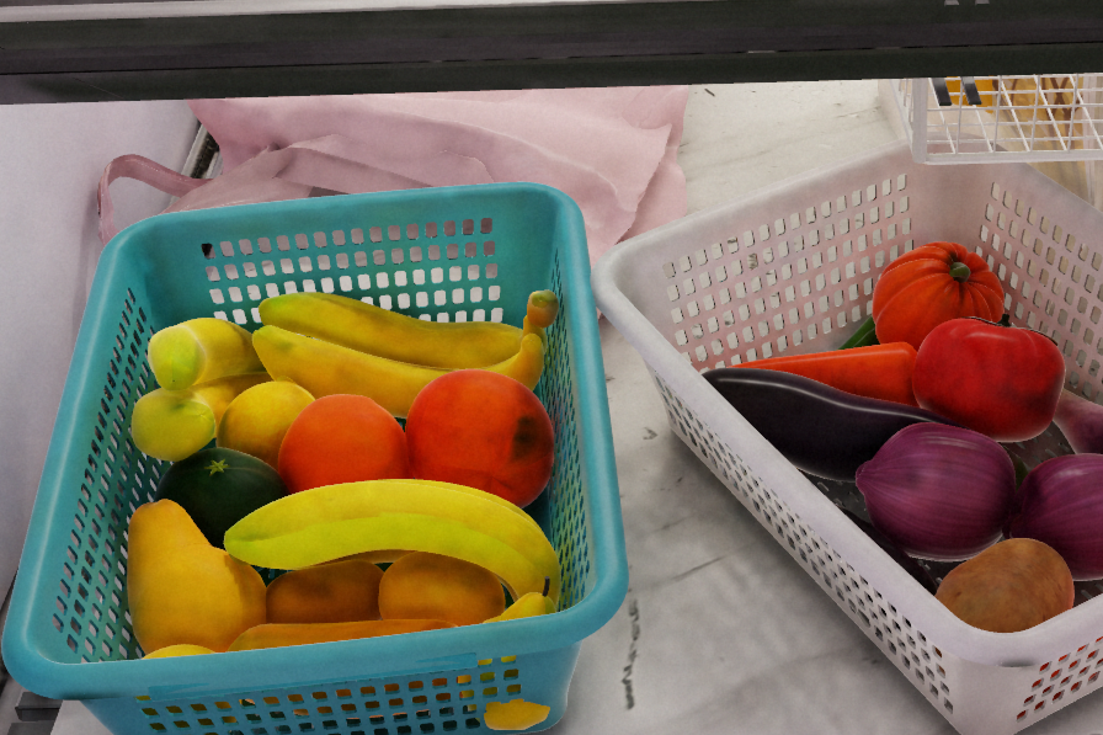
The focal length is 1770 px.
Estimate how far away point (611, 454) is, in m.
0.812
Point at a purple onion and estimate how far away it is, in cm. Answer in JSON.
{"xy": [1061, 493], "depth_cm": 83.7}
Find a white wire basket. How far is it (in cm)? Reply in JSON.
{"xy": [920, 152], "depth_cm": 60.4}
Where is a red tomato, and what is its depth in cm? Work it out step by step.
Position in the image: (954, 378)
Edges: (922, 342), (1057, 402)
Span in the image = √((1057 − 922)² + (402 − 342)²) = 148 px
Actual span ≈ 7.6 cm
Depth = focal length × actual span ÷ span in the image = 1770 × 7.6 ÷ 148 = 90.9 cm
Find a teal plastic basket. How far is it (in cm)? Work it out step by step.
Position in the image: (595, 566)
Edges: (33, 507), (614, 444)
Span in the image = √((614 − 33)² + (507 − 444)²) = 584 px
Actual span ≈ 26.2 cm
Depth = focal length × actual span ÷ span in the image = 1770 × 26.2 ÷ 584 = 79.4 cm
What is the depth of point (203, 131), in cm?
135.4
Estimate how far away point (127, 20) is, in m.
0.544
